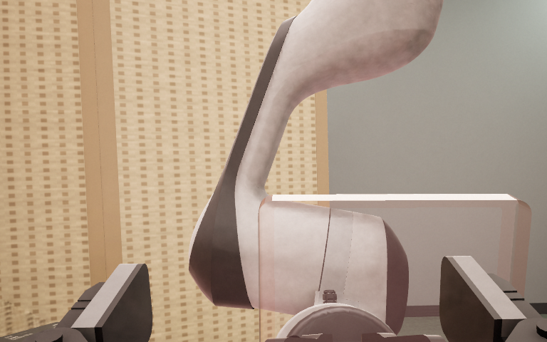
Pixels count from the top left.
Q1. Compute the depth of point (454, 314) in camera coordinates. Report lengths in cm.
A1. 13.5 cm

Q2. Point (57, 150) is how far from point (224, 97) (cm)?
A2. 38.4 cm

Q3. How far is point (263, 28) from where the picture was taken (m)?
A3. 1.290 m

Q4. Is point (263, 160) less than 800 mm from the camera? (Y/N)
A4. Y

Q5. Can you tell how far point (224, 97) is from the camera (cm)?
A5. 124.3 cm

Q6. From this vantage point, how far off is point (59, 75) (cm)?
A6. 110.0 cm

